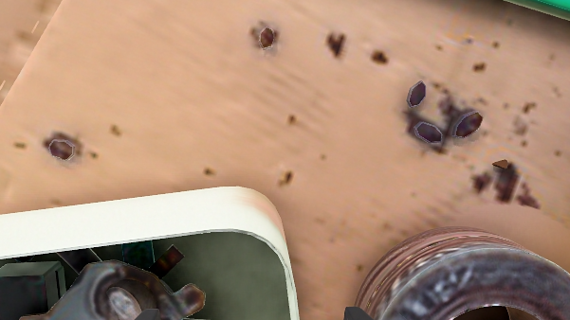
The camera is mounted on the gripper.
How far does the spot at 49,228 lie from the point of view of this shot? -> It's about 0.170 metres away.
How far does the camera sit from the spot at 326,65? -> Somewhere near 0.215 metres.
Need depth of the dark flake seen at 412,98 from the camera. -> Approximately 0.215 metres.
